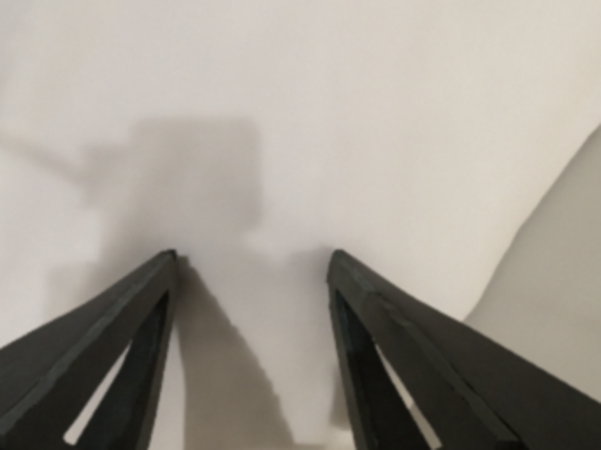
[INFO] the spot at pixel (313, 101) camera depth: 9.8cm
[INFO] camera depth of the spot at pixel (260, 440): 11.1cm
[INFO] estimated depth of the spot at pixel (190, 294): 9.8cm
[INFO] depth of the spot at pixel (204, 254): 9.7cm
[INFO] the spot at pixel (72, 268) depth from viewpoint: 8.6cm
[INFO] straight-line distance the spot at pixel (72, 268) to the spot at pixel (364, 382): 10.5cm
[INFO] lens-to-spot at pixel (354, 34) distance: 9.8cm
